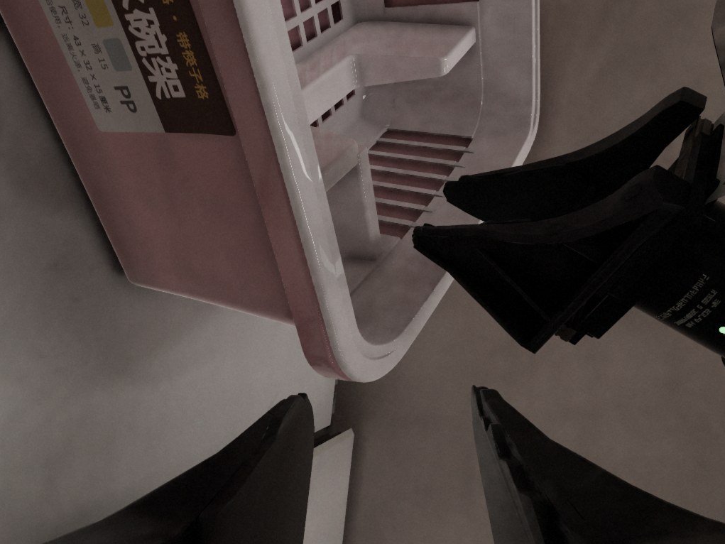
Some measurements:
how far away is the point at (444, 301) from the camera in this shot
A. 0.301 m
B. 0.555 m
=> B.
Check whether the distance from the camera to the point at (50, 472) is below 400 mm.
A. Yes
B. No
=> A.
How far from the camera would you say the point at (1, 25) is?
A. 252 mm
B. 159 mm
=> A.
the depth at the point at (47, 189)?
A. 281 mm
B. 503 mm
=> A.
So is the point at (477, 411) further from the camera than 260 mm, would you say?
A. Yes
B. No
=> B.
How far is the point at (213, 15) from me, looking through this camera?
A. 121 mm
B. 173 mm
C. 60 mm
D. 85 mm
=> B.
